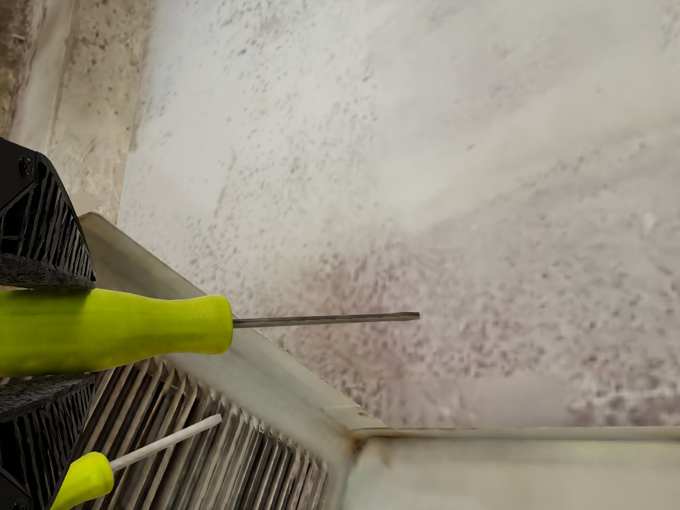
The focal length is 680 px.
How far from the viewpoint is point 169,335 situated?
194 millimetres

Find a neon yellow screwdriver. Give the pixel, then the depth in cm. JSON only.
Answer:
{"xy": [87, 323], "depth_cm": 18.0}

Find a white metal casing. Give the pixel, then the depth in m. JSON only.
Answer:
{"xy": [467, 479], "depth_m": 0.414}

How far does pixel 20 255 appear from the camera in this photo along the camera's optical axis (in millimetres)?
144

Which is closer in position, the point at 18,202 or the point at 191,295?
the point at 18,202

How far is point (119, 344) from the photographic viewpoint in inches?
7.25

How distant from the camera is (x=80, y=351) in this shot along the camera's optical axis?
0.179 meters

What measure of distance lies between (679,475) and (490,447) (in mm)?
110

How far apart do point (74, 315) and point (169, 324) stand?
0.088 feet

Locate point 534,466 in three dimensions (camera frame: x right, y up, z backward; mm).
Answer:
(113, -123, -393)

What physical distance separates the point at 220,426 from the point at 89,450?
82 mm

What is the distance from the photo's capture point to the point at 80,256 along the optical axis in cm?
17.6

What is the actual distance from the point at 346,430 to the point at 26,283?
334mm

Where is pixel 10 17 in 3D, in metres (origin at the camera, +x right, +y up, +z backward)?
(-0.588, 0.423, -1.209)

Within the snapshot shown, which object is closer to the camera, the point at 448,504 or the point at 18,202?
the point at 18,202

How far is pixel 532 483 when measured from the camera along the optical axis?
0.387 metres

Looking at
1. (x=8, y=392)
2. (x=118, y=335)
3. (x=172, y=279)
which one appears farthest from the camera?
(x=172, y=279)

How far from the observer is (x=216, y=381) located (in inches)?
16.04

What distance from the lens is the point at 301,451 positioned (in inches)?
17.51
